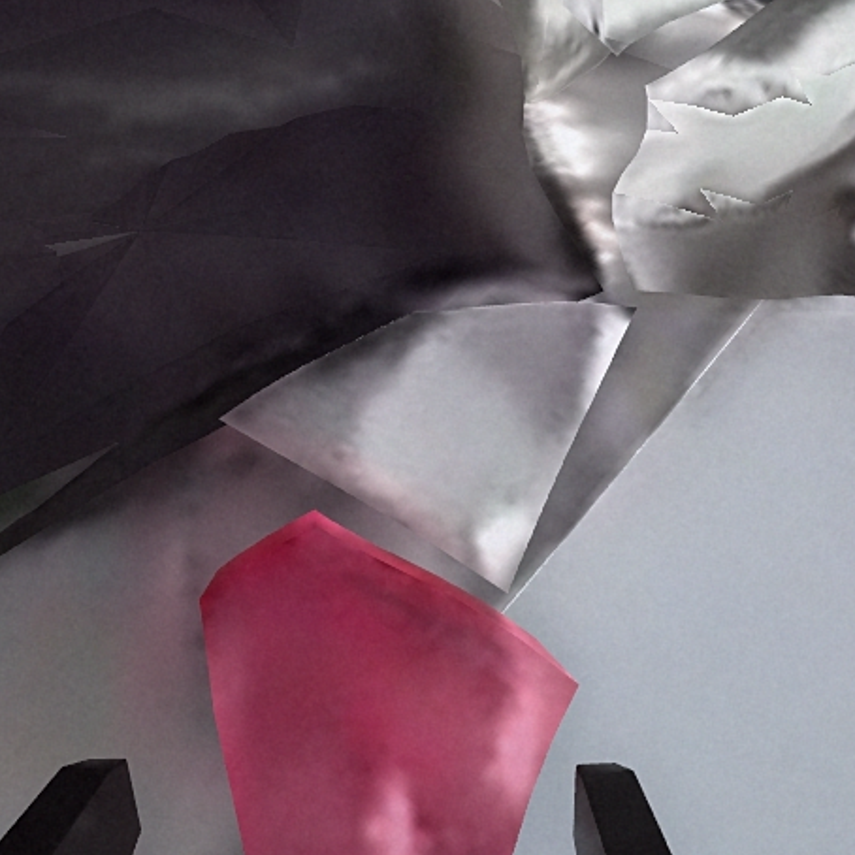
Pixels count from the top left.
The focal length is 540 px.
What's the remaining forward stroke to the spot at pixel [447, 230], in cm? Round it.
Approx. 11 cm.
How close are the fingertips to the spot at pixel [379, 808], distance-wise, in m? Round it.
Looks like 0.01 m.
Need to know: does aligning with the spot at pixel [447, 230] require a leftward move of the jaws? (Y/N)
N
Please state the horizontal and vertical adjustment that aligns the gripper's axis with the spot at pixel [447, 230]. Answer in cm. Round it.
Shift 2 cm right and 10 cm up.
